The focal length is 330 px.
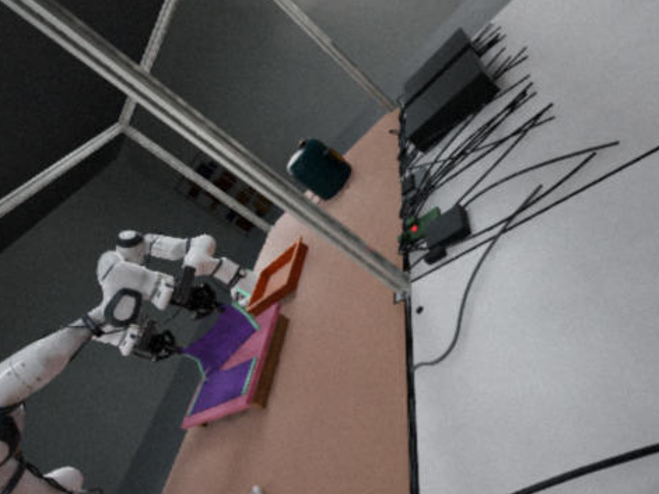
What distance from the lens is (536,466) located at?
44.2 centimetres

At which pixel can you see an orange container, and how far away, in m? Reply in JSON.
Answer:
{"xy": [269, 286], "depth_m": 1.632}

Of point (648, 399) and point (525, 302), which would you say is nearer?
point (648, 399)

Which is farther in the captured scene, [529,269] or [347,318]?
[347,318]

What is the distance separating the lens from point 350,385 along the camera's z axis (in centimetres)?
77.6

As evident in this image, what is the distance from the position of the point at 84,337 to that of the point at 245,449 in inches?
22.66

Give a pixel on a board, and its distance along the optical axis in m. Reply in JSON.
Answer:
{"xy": [259, 342], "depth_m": 1.129}

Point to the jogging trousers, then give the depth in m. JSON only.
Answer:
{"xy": [234, 323], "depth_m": 1.160}

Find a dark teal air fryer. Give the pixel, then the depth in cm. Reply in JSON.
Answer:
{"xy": [332, 170], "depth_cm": 154.8}

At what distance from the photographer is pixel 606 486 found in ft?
1.270

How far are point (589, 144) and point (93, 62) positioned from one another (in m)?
0.908

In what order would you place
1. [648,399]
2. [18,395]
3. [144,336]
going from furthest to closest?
[144,336] > [18,395] > [648,399]

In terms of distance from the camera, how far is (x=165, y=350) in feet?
4.217

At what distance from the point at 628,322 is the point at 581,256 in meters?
0.124

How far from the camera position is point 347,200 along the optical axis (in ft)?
4.788

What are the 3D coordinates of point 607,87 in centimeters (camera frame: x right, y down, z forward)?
(55.0, -32.0, 69.8)

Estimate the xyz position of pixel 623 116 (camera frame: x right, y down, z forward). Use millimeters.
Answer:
(523, -235, 632)

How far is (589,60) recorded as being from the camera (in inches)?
30.79

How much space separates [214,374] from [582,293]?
1.209 m

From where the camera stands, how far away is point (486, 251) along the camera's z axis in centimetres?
68.1

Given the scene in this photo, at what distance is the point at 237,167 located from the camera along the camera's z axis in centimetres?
65.3
